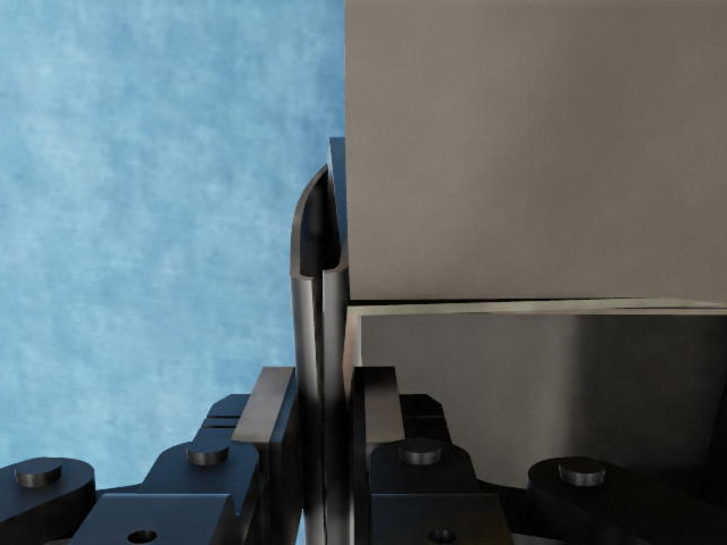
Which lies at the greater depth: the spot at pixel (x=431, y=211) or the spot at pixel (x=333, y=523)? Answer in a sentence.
The spot at pixel (x=333, y=523) is the more distant one.

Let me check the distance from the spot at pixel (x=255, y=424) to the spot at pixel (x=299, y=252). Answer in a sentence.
I'd say 31 mm.

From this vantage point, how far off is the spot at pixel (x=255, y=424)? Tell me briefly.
Depth: 124 mm.

